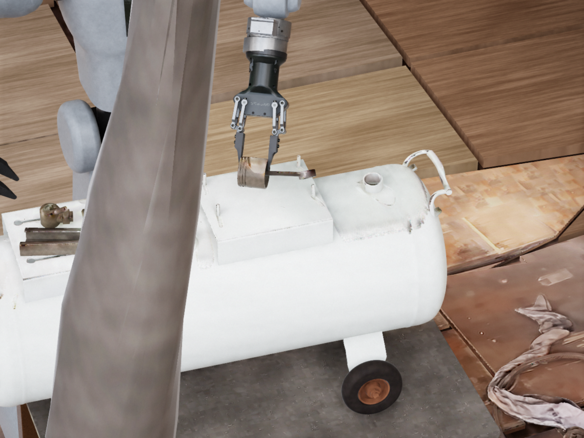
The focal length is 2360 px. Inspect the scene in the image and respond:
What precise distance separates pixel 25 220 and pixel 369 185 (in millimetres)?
595

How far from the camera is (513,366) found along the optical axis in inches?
212.97

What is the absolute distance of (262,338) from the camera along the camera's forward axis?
13.284ft

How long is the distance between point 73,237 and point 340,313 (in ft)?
1.574

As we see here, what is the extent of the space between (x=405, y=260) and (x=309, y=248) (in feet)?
0.562

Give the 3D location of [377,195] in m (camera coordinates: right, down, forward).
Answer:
(0.148, -0.042, 4.087)

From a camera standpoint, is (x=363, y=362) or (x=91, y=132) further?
(x=91, y=132)

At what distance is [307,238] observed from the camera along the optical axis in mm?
4010

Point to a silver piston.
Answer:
(253, 177)

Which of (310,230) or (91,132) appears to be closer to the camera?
(310,230)

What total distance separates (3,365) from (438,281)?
76.5cm

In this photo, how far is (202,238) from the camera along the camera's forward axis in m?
4.002

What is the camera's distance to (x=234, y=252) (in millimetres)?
3980

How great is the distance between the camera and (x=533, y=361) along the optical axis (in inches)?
213.64

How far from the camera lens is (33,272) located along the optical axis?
389.8 centimetres

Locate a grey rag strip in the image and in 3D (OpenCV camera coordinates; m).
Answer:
(540, 413), at (0.557, 0.435, 5.287)

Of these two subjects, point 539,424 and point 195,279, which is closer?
point 195,279

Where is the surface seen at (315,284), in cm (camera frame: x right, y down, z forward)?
(4.0, 11.3, 402.5)

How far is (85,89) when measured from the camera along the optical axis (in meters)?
4.534
